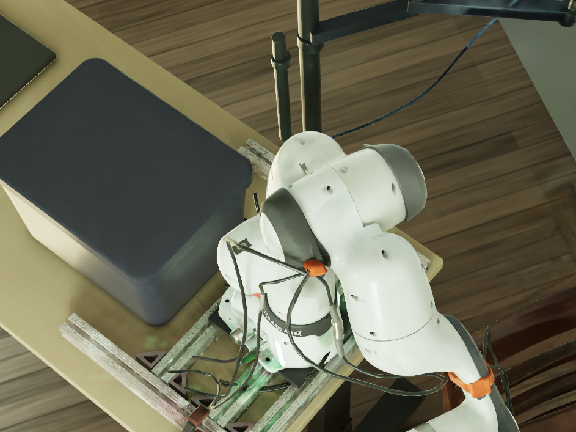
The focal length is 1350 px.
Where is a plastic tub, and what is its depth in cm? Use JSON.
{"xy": [69, 154], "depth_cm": 228.1}
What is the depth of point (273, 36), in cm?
208.9
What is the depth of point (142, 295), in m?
2.247
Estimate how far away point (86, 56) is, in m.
2.686
